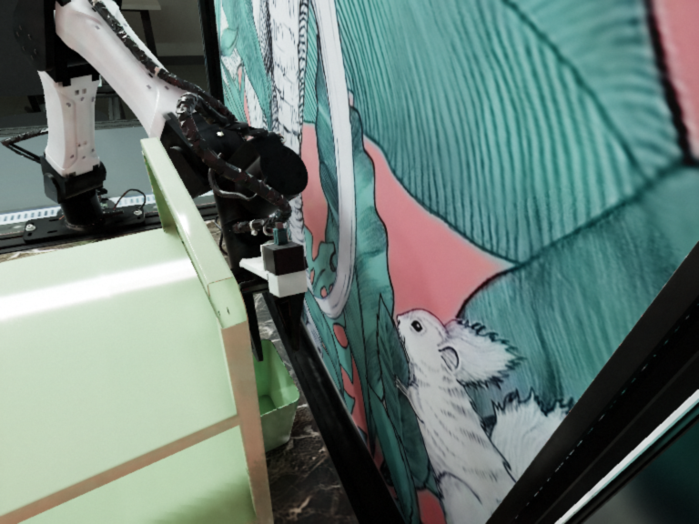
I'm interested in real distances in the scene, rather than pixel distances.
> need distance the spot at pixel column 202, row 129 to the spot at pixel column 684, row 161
around 43.3 centimetres
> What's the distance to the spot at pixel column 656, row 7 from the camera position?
around 15.0 centimetres
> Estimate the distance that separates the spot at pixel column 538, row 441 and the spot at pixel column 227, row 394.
around 19.3 centimetres
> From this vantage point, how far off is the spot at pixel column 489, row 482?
around 31.3 centimetres
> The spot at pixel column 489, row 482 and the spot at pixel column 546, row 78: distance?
around 28.1 centimetres
